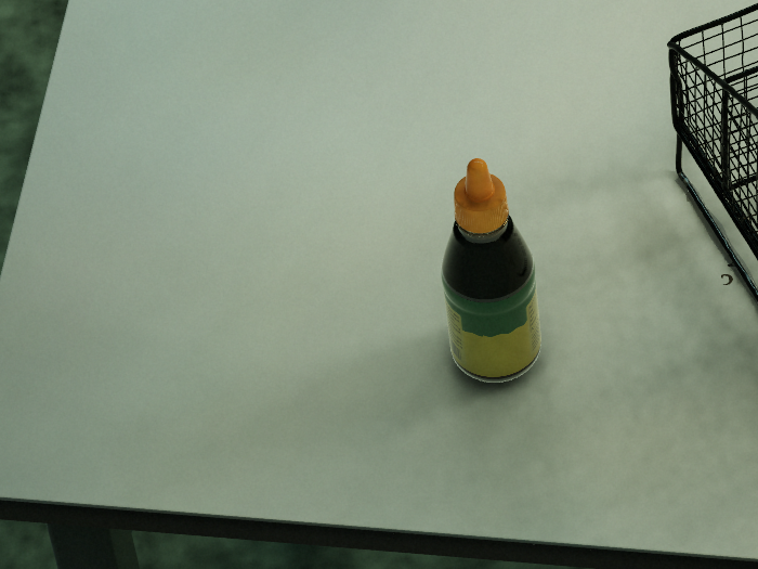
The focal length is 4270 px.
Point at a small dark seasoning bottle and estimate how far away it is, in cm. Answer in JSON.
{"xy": [505, 339], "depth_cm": 253.9}
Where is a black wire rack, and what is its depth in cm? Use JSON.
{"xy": [740, 218], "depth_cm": 258.2}
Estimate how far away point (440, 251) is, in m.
2.644
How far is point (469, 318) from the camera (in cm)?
252.5
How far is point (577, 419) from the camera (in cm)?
255.7
